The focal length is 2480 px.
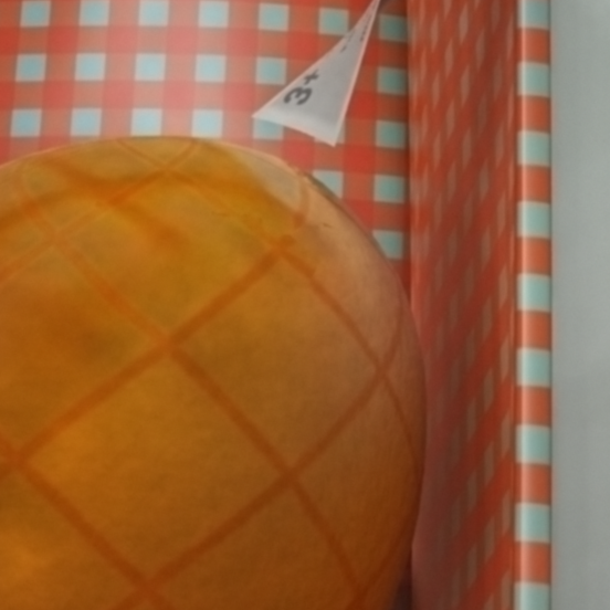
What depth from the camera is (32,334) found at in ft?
1.007

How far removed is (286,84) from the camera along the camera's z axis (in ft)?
1.409

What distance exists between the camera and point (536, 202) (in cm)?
31.7

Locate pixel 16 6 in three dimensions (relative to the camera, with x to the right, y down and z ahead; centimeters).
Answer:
(-5.1, -5.3, 43.6)

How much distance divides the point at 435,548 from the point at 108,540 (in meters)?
0.075

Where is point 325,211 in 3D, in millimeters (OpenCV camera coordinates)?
(3, -12, 331)

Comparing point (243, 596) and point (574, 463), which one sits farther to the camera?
point (574, 463)

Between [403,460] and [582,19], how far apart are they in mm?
138

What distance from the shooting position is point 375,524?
1.056ft

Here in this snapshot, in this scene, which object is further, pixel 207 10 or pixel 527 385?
pixel 207 10

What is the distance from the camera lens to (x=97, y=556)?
11.90 inches

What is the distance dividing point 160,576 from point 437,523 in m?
0.071

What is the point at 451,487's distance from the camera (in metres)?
0.355

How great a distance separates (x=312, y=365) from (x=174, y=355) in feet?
0.063

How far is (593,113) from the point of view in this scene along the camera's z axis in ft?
1.423

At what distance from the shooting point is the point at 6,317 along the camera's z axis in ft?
1.014

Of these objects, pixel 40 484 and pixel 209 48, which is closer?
pixel 40 484
